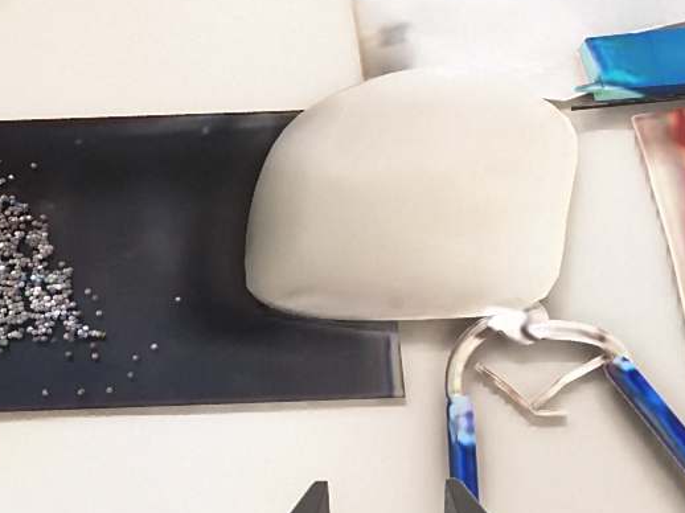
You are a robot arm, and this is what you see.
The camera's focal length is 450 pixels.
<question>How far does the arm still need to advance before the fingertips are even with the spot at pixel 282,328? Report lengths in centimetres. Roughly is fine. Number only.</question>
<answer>6</answer>
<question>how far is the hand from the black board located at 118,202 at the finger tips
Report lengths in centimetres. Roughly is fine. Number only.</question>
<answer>14</answer>
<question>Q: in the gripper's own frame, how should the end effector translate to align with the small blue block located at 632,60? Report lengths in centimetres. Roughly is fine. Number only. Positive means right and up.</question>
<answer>[9, 10]</answer>
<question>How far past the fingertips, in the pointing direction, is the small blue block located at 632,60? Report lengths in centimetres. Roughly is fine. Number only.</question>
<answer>10</answer>
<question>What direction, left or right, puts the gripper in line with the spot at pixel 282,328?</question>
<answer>left</answer>
